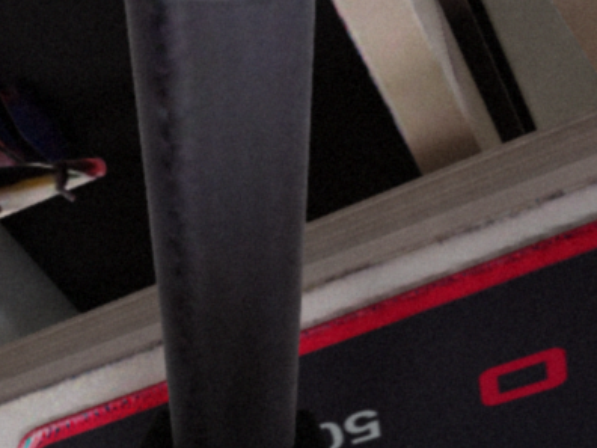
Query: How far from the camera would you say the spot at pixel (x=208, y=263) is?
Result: 7.3 cm
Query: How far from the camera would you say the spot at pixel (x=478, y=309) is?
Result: 16.2 cm
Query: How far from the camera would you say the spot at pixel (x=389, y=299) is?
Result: 16.4 cm
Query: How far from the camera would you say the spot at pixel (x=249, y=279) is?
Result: 7.5 cm
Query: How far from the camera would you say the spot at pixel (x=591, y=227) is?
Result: 14.9 cm
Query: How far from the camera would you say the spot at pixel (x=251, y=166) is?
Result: 6.7 cm
